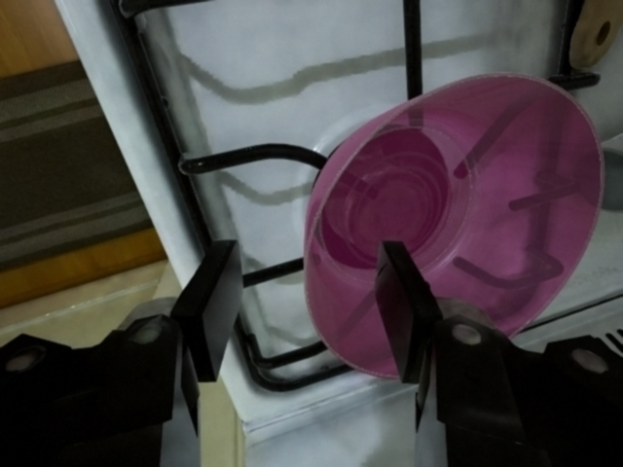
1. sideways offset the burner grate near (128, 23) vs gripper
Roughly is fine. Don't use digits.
Left by seven centimetres
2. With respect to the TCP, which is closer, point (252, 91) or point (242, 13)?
Point (252, 91)
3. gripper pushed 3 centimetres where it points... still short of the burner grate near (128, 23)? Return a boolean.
True
